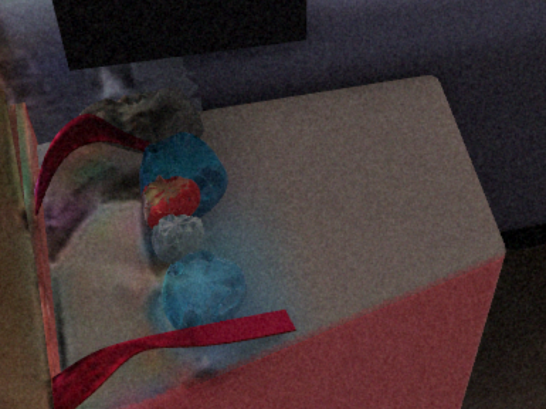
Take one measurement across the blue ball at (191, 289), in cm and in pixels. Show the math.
True size ≈ 4.6 cm
Opposite edges: (161, 295), (245, 279)
Apparent size = √((245 - 161)² + (295 - 279)²) = 86 px
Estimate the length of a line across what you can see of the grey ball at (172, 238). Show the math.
True size ≈ 2.8 cm
Opposite edges: (151, 238), (202, 238)
Apparent size = 202 - 151 = 51 px
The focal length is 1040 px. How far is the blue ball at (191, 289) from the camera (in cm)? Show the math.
Depth = focal length × true size / apparent size = 1040 × 4.6 / 86 = 55.6 cm
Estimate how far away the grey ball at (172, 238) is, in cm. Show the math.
Depth = focal length × true size / apparent size = 1040 × 2.8 / 51 = 57.1 cm
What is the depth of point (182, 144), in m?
0.617
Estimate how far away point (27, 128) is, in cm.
62.1
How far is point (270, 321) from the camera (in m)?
0.574
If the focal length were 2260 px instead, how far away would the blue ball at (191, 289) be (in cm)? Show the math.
Depth = focal length × true size / apparent size = 2260 × 4.6 / 86 = 120.9 cm
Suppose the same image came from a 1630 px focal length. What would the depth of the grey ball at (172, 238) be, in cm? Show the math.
Depth = focal length × true size / apparent size = 1630 × 2.8 / 51 = 89.5 cm
